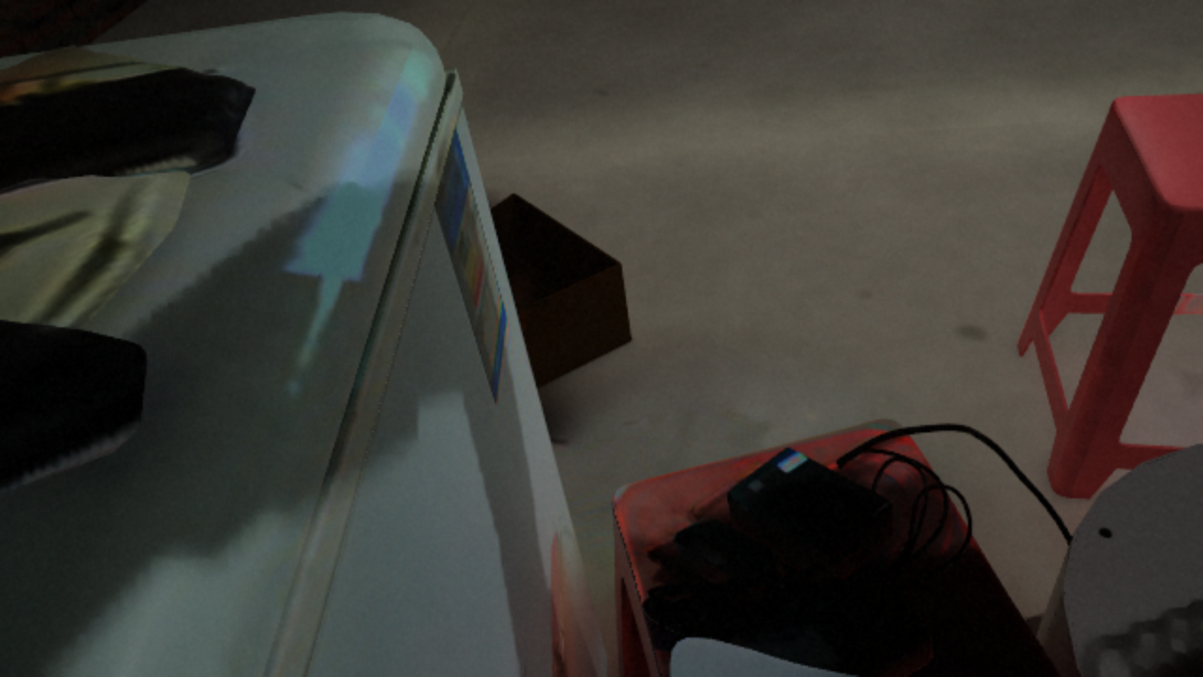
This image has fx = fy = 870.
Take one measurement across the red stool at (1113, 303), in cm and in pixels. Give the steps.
Real span ≈ 52.8 cm
Opposite edges: (1086, 498), (1142, 96)
Span in pixels = √((1142 - 1086)² + (498 - 96)²) = 406 px
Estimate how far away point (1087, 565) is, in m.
0.819
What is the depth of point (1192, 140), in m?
1.018
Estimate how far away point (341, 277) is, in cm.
34.3
